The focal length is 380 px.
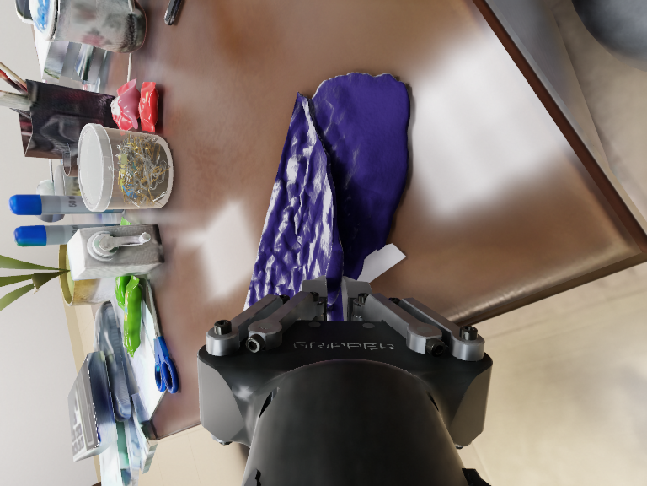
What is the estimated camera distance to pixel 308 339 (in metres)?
0.13

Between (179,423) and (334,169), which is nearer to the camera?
(334,169)

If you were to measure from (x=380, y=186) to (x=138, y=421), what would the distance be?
1.730ft

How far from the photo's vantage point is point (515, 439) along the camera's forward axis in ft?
3.05

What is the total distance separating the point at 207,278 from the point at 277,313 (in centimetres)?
30.3

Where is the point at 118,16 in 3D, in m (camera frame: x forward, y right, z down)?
(0.443, -0.241, -0.265)

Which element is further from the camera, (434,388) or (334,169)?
(334,169)

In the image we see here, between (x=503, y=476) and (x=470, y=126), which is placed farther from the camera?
(x=503, y=476)

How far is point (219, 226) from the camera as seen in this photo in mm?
389

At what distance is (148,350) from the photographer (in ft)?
1.78

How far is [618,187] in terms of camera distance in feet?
0.58

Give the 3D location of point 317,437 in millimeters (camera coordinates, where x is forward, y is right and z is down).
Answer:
(68, -1, 35)

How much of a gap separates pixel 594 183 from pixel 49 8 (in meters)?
0.52

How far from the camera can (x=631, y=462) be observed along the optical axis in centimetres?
77.2

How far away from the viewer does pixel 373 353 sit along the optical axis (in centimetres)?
11.9

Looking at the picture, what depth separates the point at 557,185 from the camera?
0.582 feet

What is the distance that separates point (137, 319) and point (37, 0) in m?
0.39
